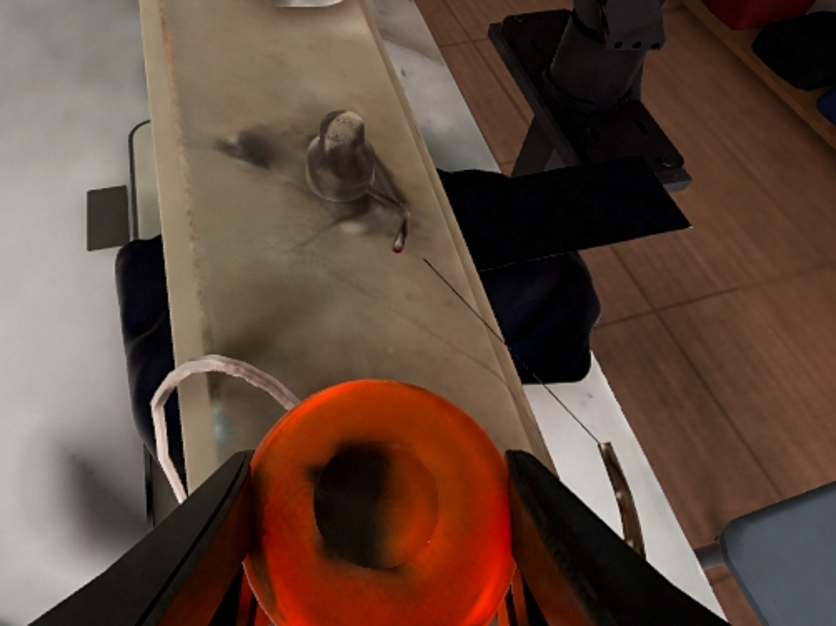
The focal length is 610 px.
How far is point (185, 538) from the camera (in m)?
0.07
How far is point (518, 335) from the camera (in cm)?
34.1
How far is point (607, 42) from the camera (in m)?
0.42
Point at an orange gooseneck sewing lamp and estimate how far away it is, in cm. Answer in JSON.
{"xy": [410, 510], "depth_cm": 8.4}
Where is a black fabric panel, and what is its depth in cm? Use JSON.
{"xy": [573, 192], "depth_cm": 35.8}
